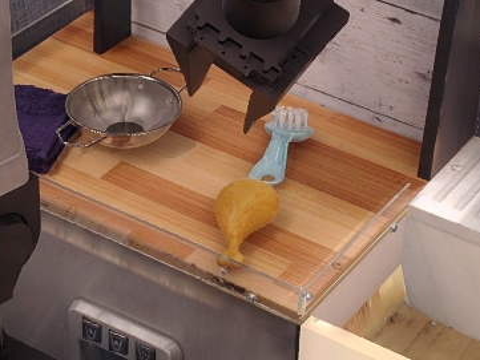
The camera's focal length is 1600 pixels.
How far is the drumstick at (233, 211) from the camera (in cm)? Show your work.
Actual size ≈ 4.1 cm
Endpoints: (215, 199), (258, 228)
Apparent size = sqrt((258 - 215)^2 + (228 - 199)^2) = 52 px
Depth = focal length * actual size / apparent size = 1600 * 4.1 / 52 = 126.2 cm
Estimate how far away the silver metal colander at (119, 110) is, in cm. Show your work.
Actual size ≈ 9.6 cm
Endpoints: (68, 116), (183, 103)
Apparent size = sqrt((183 - 68)^2 + (116 - 103)^2) = 116 px
Depth = focal length * actual size / apparent size = 1600 * 9.6 / 116 = 132.4 cm
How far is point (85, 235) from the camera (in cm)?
127.4
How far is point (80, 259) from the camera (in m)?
1.292
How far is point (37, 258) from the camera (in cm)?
132.3
